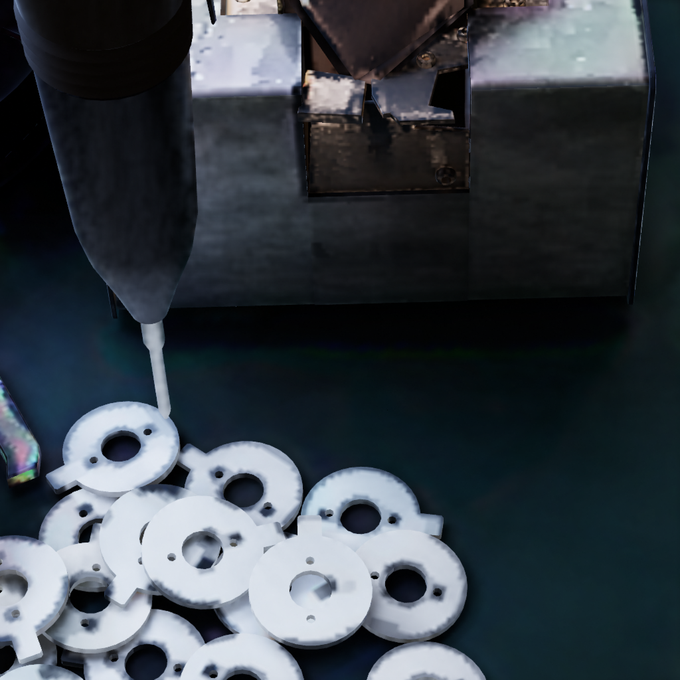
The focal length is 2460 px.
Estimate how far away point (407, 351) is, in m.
0.592
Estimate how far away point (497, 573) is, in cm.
55.4
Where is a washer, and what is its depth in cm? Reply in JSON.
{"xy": [289, 615], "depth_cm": 54.1}
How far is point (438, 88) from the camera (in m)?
0.573
